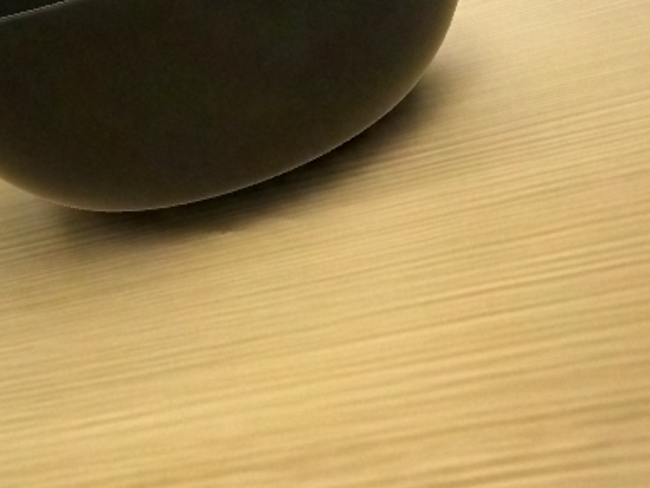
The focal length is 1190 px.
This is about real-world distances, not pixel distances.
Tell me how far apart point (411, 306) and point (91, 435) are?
0.214 feet

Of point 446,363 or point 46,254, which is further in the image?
point 46,254

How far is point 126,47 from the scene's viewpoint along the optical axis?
0.256 m

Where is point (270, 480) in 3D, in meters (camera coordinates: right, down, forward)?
(-0.009, 0.038, 0.192)

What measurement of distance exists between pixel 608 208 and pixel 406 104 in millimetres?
101

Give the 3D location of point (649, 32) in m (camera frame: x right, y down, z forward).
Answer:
(0.087, -0.057, 0.323)

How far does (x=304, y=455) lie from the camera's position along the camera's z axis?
195mm

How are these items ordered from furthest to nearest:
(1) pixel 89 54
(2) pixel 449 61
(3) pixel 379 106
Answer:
1. (2) pixel 449 61
2. (3) pixel 379 106
3. (1) pixel 89 54

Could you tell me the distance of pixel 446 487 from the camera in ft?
0.583

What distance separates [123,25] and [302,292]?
0.228 feet

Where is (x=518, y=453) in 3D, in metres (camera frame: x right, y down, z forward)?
(0.029, 0.031, 0.180)

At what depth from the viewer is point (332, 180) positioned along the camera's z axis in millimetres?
298

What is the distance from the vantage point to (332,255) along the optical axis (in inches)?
10.20

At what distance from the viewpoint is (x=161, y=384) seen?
9.07 inches

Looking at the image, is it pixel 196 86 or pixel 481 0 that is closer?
pixel 196 86

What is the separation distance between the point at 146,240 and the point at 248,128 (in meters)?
0.044

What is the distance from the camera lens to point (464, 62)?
348 mm

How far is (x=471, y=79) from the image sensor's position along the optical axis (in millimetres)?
333

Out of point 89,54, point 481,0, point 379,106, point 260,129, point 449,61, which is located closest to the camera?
point 89,54

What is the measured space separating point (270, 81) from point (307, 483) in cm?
11.0

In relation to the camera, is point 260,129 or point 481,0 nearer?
point 260,129

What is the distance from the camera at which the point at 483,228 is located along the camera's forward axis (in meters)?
0.249
